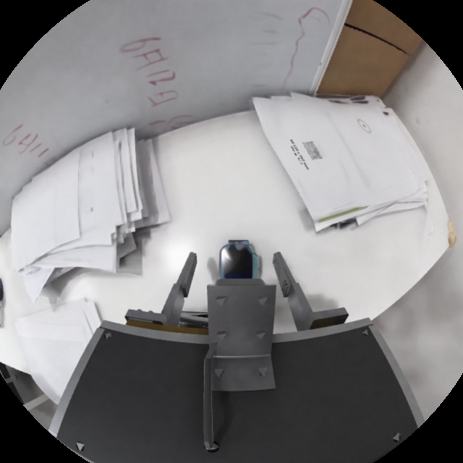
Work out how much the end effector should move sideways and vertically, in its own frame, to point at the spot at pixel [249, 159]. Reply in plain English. Shift 22mm right and 93mm up.
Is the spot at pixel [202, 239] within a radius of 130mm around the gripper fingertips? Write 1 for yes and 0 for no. 1
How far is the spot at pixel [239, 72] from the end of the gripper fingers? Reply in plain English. roughly 252mm
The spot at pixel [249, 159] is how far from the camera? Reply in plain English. It's 258mm away.
